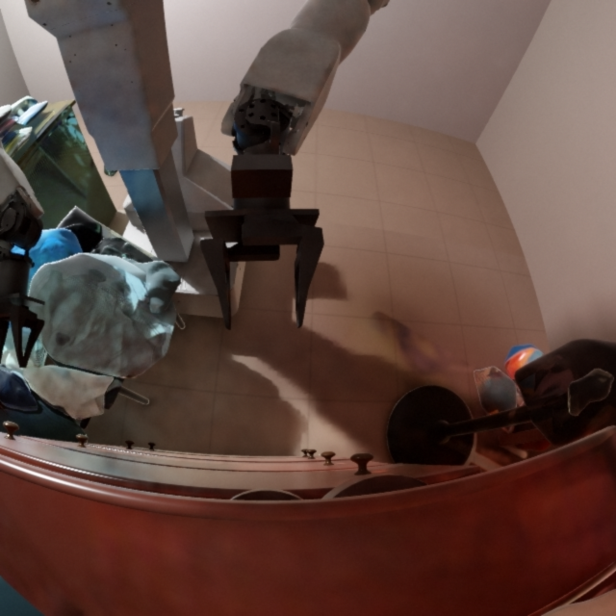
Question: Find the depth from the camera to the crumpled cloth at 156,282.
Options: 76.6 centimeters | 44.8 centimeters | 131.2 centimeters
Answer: 76.6 centimeters

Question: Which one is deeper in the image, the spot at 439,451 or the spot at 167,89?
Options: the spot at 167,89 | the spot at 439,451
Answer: the spot at 439,451

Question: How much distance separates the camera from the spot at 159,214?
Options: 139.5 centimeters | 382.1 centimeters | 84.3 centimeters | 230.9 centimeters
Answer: 84.3 centimeters

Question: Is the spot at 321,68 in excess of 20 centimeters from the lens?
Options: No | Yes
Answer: Yes

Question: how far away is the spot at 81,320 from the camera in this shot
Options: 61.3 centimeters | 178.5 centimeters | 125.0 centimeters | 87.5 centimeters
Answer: 61.3 centimeters

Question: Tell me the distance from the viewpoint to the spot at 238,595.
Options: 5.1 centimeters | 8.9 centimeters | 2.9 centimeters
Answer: 8.9 centimeters

